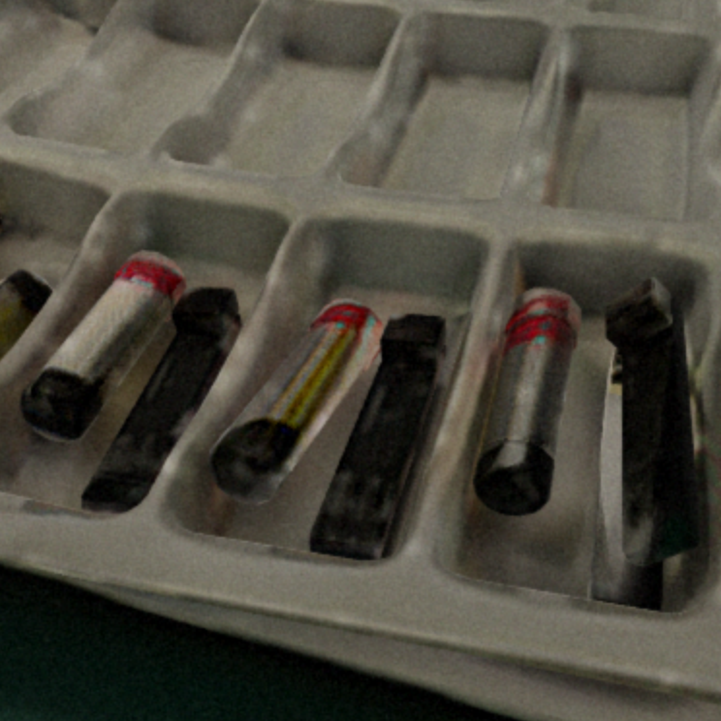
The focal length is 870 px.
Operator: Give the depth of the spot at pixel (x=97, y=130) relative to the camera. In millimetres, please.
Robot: 288
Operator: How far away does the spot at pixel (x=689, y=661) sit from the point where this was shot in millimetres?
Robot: 133
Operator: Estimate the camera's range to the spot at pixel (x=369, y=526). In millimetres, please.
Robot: 155
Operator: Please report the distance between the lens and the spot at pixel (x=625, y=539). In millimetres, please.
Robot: 155
